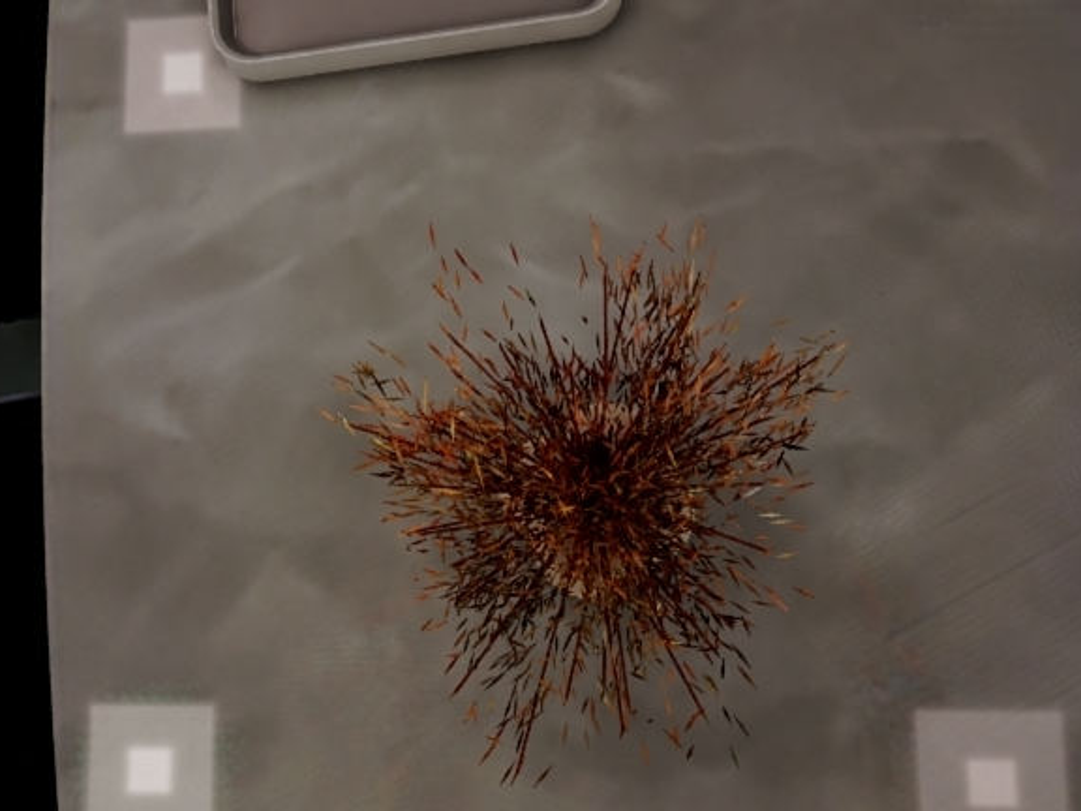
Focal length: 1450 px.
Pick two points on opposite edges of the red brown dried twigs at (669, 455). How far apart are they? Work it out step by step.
Actual size ≈ 22.8 cm
Edge pixels: (452, 606), (832, 343)
Apparent size = √((832 - 452)² + (606 - 343)²) = 462 px
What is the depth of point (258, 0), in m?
0.953
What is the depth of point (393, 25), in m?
0.935
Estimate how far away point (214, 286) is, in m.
0.942
